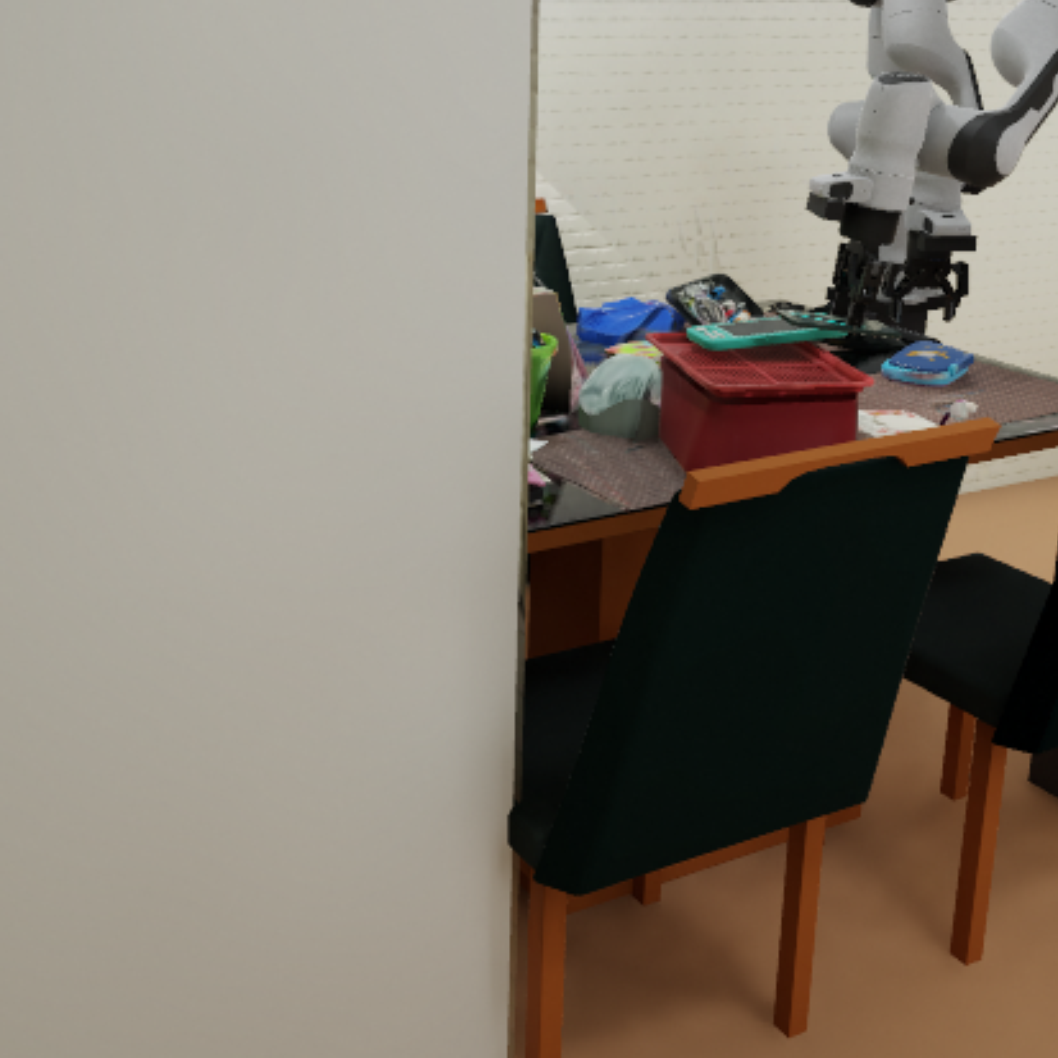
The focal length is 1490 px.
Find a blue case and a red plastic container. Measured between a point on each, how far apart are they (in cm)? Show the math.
Blue case: at (920, 365), depth ~ 242.3 cm
Red plastic container: at (780, 377), depth ~ 203.9 cm
Difference across the image ~ 32.0 cm
Depth difference = 242.3 - 203.9 = 38.4 cm
Total distance = sqrt(difference across the image**2 + depth difference**2) = sqrt(32.0**2 + 38.4**2) = 50.0 cm
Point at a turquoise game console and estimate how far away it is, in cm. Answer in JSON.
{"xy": [749, 329], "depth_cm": 215.8}
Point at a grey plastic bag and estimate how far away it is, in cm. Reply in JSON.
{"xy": [613, 400], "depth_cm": 219.6}
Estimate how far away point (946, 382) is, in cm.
240.3
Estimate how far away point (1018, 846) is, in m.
2.54
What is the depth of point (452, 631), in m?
1.70
